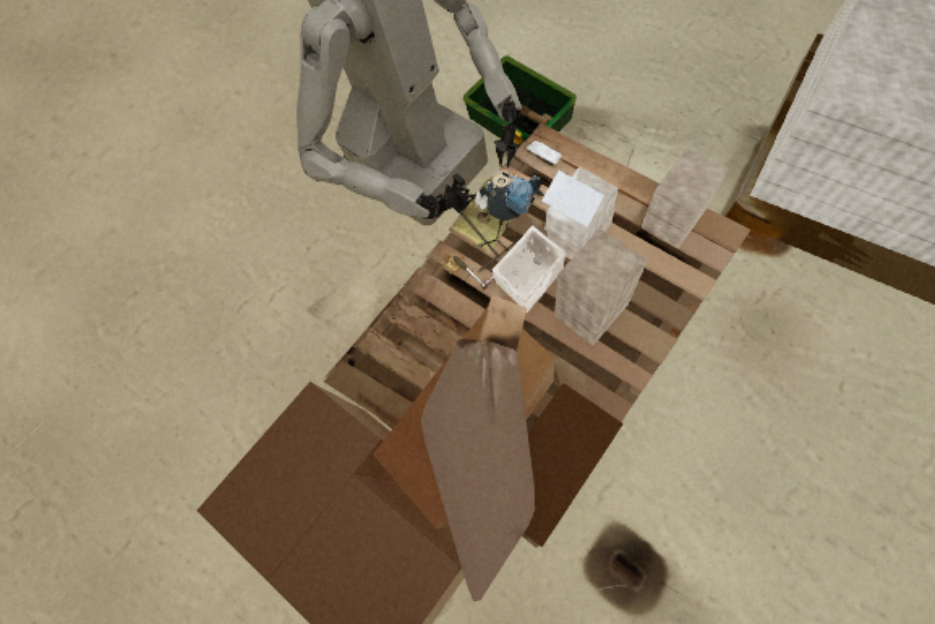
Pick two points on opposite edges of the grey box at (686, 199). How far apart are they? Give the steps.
Actual size: about 20.3 cm
Opposite edges: (659, 184), (705, 210)
Apparent size = sqrt((705 - 659)^2 + (210 - 184)^2) = 53 px
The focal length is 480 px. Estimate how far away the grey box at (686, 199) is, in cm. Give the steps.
Depth = focal length * actual size / apparent size = 480 * 20.3 / 53 = 183.8 cm
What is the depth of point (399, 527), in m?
1.417
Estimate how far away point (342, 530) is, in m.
1.424
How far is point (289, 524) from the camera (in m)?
1.439
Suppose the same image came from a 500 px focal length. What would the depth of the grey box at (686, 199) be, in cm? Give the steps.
Depth = focal length * actual size / apparent size = 500 * 20.3 / 53 = 191.5 cm
